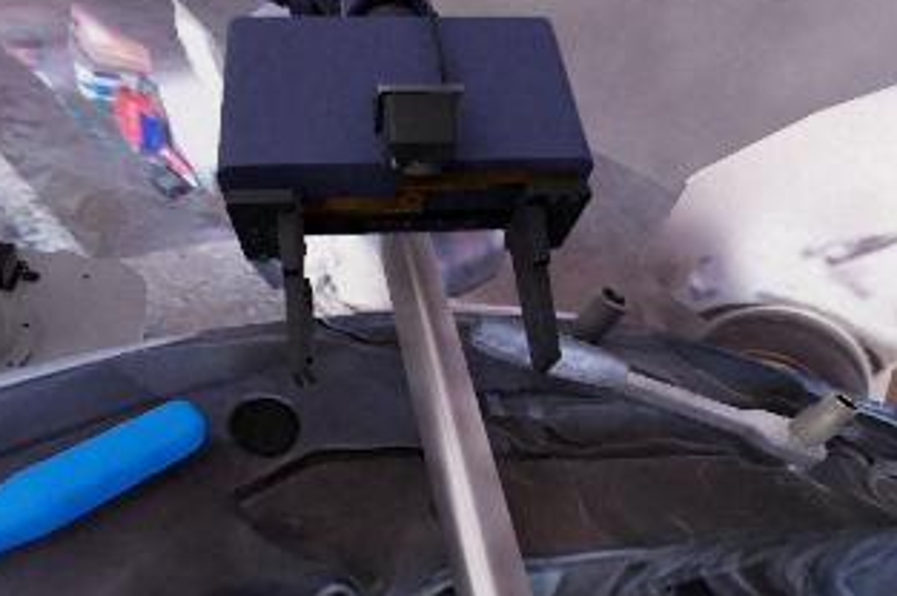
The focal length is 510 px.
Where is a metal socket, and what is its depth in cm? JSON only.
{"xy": [594, 325], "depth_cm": 38.3}
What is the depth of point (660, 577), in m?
0.31
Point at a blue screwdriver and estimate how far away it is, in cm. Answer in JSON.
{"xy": [64, 479], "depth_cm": 18.1}
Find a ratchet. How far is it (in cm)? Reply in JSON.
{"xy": [723, 416], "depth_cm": 34.1}
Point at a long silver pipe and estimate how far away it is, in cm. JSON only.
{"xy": [437, 391], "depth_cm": 25.3}
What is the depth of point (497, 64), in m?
0.21
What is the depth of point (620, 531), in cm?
26.5
